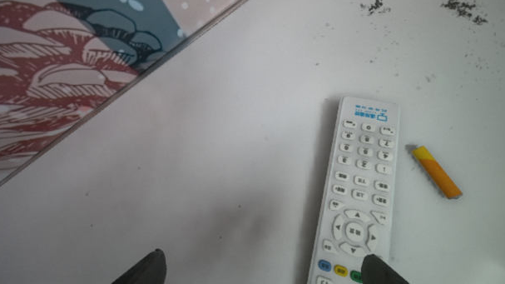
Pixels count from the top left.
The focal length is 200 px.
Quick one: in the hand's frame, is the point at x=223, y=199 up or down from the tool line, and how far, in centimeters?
The gripper should go 3.1 centimeters down.
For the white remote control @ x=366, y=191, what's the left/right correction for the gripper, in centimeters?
It comes to 7.7 centimeters right.
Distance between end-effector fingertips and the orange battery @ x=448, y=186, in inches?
Distance is 6.1 inches.
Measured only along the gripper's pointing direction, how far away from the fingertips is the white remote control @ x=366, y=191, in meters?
About 0.061 meters.
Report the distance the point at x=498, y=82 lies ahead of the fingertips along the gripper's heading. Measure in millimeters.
130 millimeters along the approach axis.
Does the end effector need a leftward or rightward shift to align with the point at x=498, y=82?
Confirmed: right.
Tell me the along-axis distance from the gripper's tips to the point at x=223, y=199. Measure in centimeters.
Still 8.3 centimeters.
